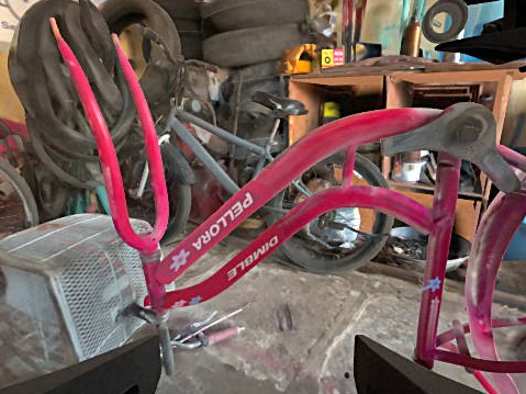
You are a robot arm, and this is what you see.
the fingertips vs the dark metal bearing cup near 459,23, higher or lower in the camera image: lower
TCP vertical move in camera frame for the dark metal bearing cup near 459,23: up
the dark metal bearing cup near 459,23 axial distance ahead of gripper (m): 0.19
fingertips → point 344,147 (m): 0.34
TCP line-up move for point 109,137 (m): 0.25 to the left and 0.08 up
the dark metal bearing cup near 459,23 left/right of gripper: right
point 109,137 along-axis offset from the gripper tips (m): 0.36
